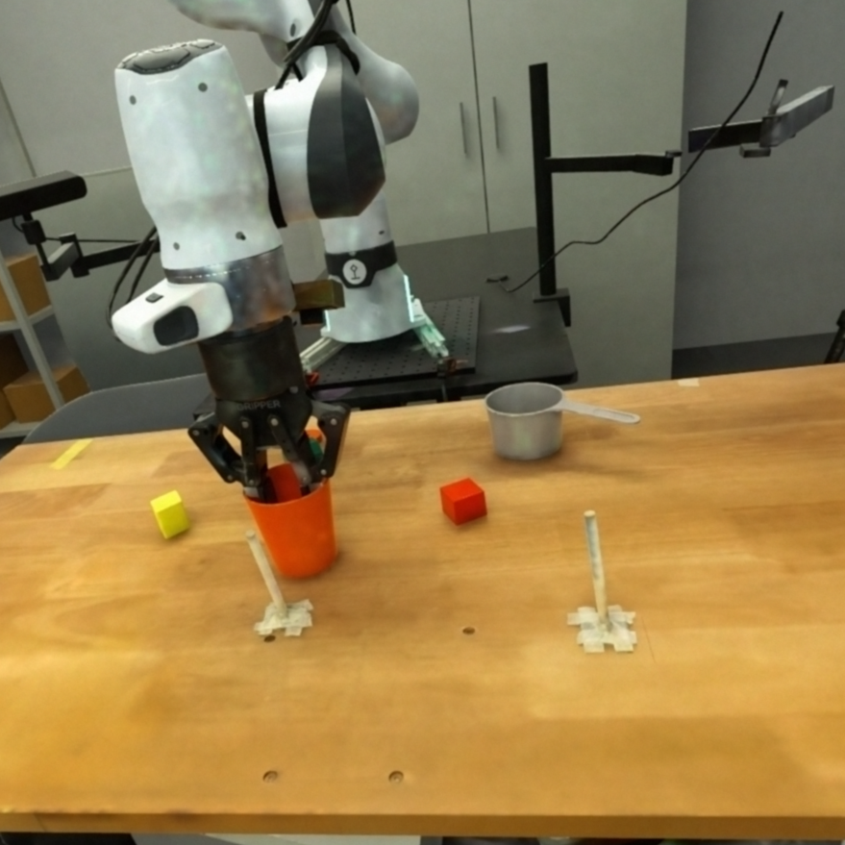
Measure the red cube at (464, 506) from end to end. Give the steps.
Physical size ~ 4.1 cm
Opposite edges: (456, 481), (470, 520)
Size in pixels = sqrt((470 - 456)**2 + (520 - 481)**2) = 41 px
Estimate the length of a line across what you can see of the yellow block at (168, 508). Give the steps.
Physical size ~ 4.3 cm
Opposite edges: (163, 495), (178, 533)
Size in pixels = sqrt((178 - 163)**2 + (533 - 495)**2) = 41 px
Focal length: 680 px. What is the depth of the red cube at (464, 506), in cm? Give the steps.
Distance = focal length * physical size / size in pixels = 680 * 4.1 / 41 = 68.0 cm
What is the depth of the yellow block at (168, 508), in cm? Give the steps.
Distance = focal length * physical size / size in pixels = 680 * 4.3 / 41 = 71.3 cm
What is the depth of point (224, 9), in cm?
59.6
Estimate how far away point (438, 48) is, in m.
2.017
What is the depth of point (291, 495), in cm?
64.0
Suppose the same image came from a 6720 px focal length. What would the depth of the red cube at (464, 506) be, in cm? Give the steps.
Distance = focal length * physical size / size in pixels = 6720 * 4.1 / 41 = 672.0 cm
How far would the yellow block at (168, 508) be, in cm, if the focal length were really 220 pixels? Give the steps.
Distance = focal length * physical size / size in pixels = 220 * 4.3 / 41 = 23.1 cm
